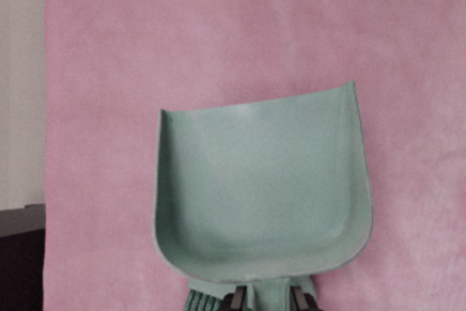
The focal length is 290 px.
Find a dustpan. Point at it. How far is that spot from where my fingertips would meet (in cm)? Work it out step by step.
Where the fingertips would meet: pixel (268, 304), depth ~ 18.4 cm
Dustpan: pixel (283, 172), depth ~ 20.7 cm
Forward = object depth - fingertip depth = 20.7 - 18.4 = 2.3 cm
Right of the fingertips ~ 1.1 cm
Down from the fingertips ~ -8.6 cm
Distance = sqrt(forward**2 + right**2 + down**2) = sqrt(2.3**2 + 1.1**2 + (-8.6)**2) = 9.0 cm
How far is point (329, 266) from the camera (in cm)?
17.9
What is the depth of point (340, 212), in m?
0.208
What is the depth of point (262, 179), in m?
0.207
